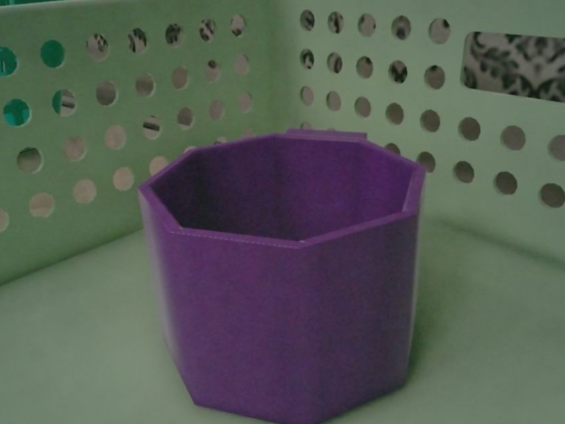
Input: What depth would a depth sensor at the camera report for the spot at [100, 213]? Report lengths in cm.
Output: 18.9 centimetres
Input: Estimate the extra distance from the camera to the spot at [538, 233] compared with the cup at [320, 253]. Report lengths in cm.
Output: 7.3 centimetres
Input: Guess how far the spot at [366, 19] is from the lens. Report lengths in cm.
Output: 24.8 centimetres
